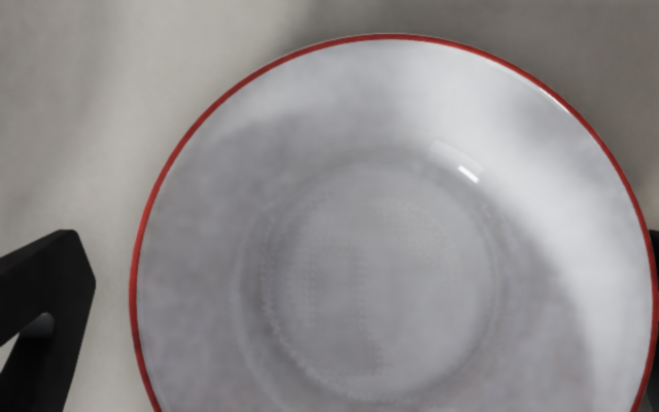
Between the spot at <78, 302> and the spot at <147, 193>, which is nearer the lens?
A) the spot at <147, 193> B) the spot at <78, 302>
B
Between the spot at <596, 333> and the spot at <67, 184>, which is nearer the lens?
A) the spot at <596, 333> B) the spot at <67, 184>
A
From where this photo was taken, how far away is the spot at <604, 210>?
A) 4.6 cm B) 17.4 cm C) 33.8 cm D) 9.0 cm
D
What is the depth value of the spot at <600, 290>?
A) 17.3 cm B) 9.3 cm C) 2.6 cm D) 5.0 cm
B
